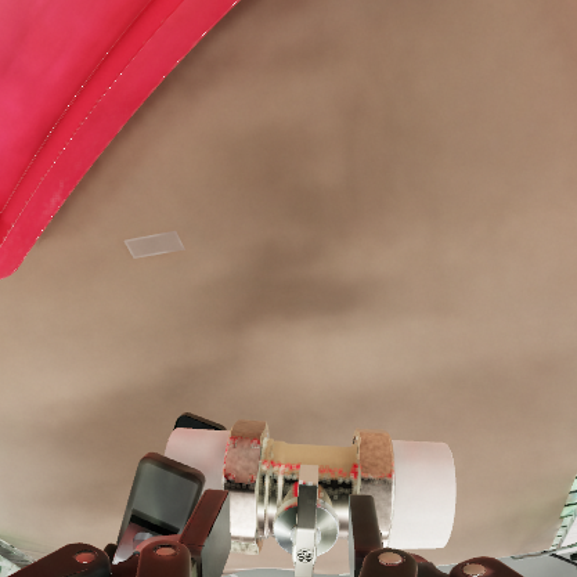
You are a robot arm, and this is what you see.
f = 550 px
Compare the depth of the surface at (53,17) and the surface at (360,480); which is closer to the camera? Answer in a sentence.
Answer: It's the surface at (360,480).
The surface at (121,518) and the surface at (270,177): which is further from the camera? Answer in a sentence.
Answer: The surface at (121,518) is the farther one.
Distance of the surface at (51,248) from the lens? Tell me briefly.
Answer: Somewhere near 11.8 in.
Estimate the true distance between the surface at (121,518) and the surface at (270,177). Tell me briefly.
Answer: Approximately 20.0 in.
